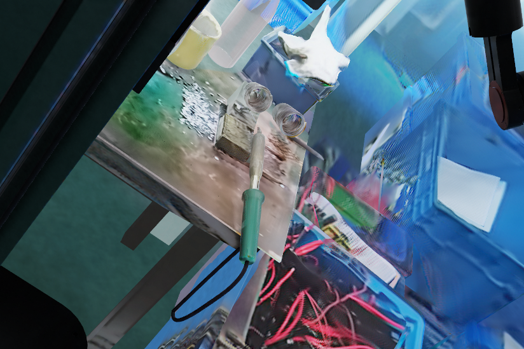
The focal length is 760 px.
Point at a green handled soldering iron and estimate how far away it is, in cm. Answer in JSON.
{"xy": [253, 206], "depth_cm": 103.4}
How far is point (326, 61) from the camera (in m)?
1.25
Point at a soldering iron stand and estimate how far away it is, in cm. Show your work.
Position in the image: (227, 138)
Opposite edges: (218, 109), (255, 124)
Apparent size = √((255 - 218)² + (124 - 109)²) = 40 px
True size ≈ 6.1 cm
Depth = focal length × true size / apparent size = 760 × 6.1 / 40 = 115.9 cm
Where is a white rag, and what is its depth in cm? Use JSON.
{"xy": [326, 66], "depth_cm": 125.3}
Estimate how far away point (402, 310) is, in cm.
153.1
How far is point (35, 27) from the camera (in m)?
0.39
